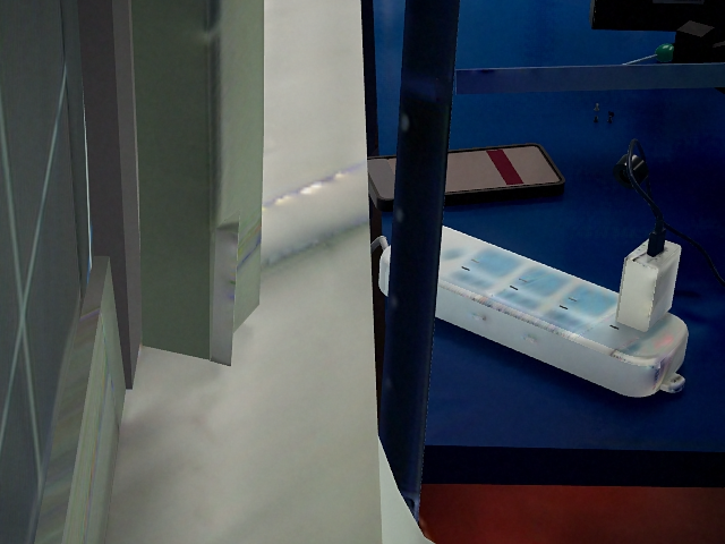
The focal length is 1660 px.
How long would a straight line from the white power strip at pixel [530, 326] to the white charger plug at pixel [637, 280] be? [feet]
approximately 0.3 ft

What's the depth of the phone at pixel [528, 163] in this frame? [feet]
approximately 4.7 ft

Estimate depth: the white charger plug at pixel [637, 280]. [feet]
approximately 3.9 ft

Work out which of point [547, 163] and the white power strip at pixel [530, 326] is closer to the camera.
the white power strip at pixel [530, 326]

quick q: point [496, 162] under 2.5 ft from the cam? Return a boolean.
false

What's the depth to the black cable at pixel [631, 176]? [feet]
approximately 3.8 ft

Where along the depth axis is point [607, 299], counting from the camera? [feet]
approximately 4.0 ft

I'd like to know the distance between the black cable at pixel [631, 176] and the phone at pixel [528, 163]. [feet]
approximately 0.9 ft

